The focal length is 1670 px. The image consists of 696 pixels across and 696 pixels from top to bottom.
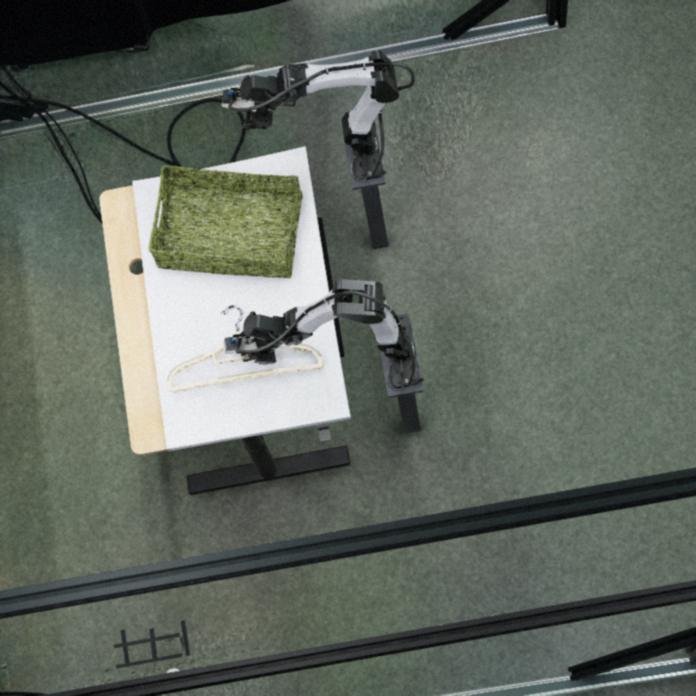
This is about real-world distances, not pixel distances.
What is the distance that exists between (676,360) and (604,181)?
63.8cm

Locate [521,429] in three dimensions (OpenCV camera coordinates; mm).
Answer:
(528, 247, 5098)

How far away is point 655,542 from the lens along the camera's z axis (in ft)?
16.246

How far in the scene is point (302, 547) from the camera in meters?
2.884

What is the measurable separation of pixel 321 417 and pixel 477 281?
1010 millimetres

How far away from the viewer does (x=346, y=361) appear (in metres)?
5.212

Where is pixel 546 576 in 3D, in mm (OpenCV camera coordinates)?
(587, 675, 4941)

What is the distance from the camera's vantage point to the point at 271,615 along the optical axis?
4962mm

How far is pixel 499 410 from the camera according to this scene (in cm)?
512.2

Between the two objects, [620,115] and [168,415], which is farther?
[620,115]

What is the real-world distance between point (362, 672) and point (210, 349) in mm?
1082

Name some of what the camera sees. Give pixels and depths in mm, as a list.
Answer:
- beige clothes hanger [319,356]: 4502 mm
- green woven basket [191,263]: 4647 mm

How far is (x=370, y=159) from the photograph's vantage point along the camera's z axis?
4.695 metres

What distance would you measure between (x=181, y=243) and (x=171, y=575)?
1.915 metres

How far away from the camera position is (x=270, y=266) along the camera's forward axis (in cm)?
454.8

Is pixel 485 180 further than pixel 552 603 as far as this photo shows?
Yes

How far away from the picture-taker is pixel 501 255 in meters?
5.293

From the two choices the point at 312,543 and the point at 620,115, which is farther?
the point at 620,115
